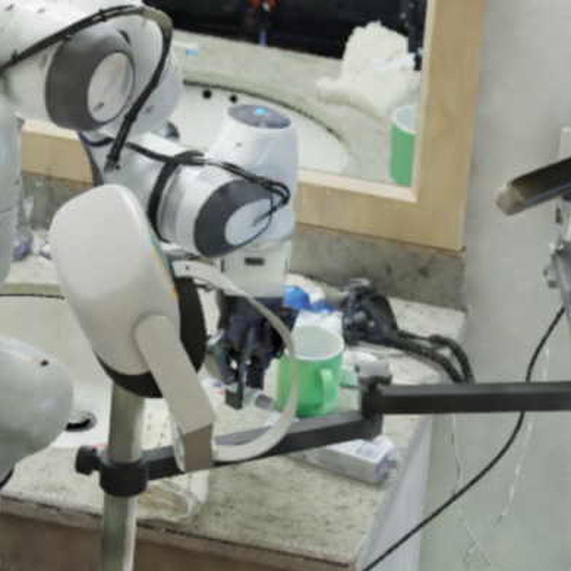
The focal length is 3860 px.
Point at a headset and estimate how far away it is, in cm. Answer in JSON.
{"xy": [88, 243], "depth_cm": 328.3}
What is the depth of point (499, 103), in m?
4.466
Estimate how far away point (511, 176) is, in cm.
451.5
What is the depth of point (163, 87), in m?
3.786
